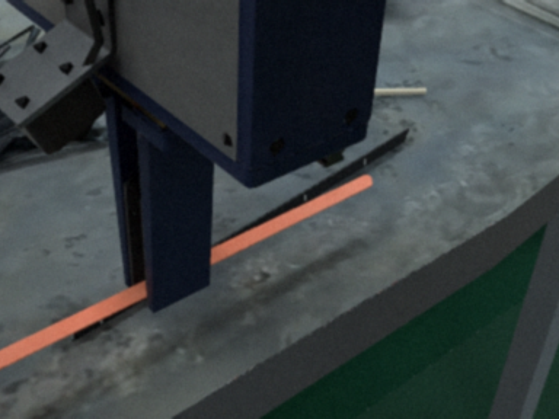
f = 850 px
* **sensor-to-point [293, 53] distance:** 8.2 inches
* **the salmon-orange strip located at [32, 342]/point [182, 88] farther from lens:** The salmon-orange strip located at [32, 342]
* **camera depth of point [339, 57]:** 8.6 inches
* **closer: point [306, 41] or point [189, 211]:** Point [306, 41]
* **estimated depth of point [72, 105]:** 10.0 inches
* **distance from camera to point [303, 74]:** 8.4 inches
